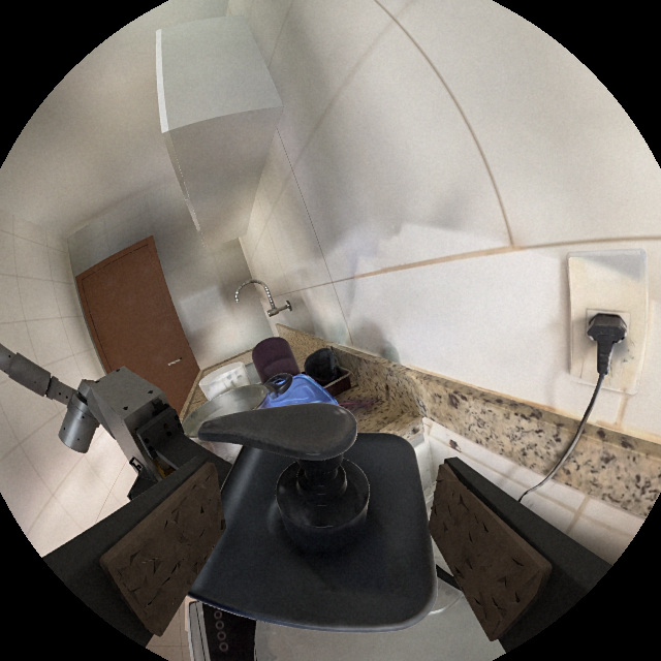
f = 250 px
**nearer the camera? the spot at [273, 398] or the spot at [363, 476]
Tell me briefly.**
The spot at [363, 476] is in front.

**Compare the depth of the spot at [123, 426] and the spot at [207, 370]. Which is farther? Tell me briefly.**
The spot at [207, 370] lies farther out.

**Distance of the spot at [367, 595] from the lens? Tell me briefly.**
Roughly 45 mm from the viewpoint.

**Distance of the spot at [128, 509] from the lens? Tell me briefly.**
Roughly 28 mm from the viewpoint.

**Give the depth of the spot at [604, 260] relative to the camera. Tell me briefly.**
108 mm.

